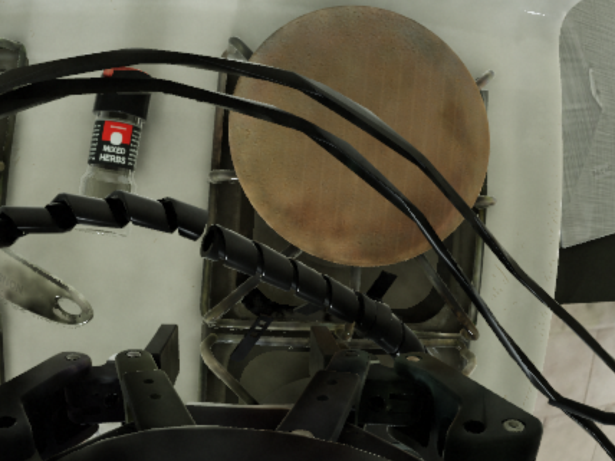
<question>Operator question: is the burner grate at pixel (453, 303) to the gripper's left in this view? (yes/no)</question>
<answer>No</answer>
<question>Operator question: is the spot at pixel (117, 315) to the gripper's left in this view? (yes/no)</question>
<answer>Yes</answer>
<question>Operator question: is the spot at pixel (493, 56) to the gripper's left in this view? (yes/no)</question>
<answer>No</answer>
<question>Operator question: is the spot at pixel (496, 167) to the gripper's left in this view? (yes/no)</question>
<answer>No</answer>
<question>Project the fingertip-to-spot at pixel (117, 315) vector onto the approach axis: how long is it in mm? Tell me briefly.</question>
<answer>147 mm or so.</answer>
<question>Vertically, in the tool's frame, how far is it from the tool tip's line to the spot at pixel (496, 167) in mm? Answer in a sentence.</question>
<answer>That's 83 mm up, gripper frame.</answer>
<question>For the gripper to line up with the spot at pixel (493, 56), what vertical move in the end effector's frame is needed in mm? Tell me briefly.</question>
<answer>178 mm up relative to the gripper axis.</answer>
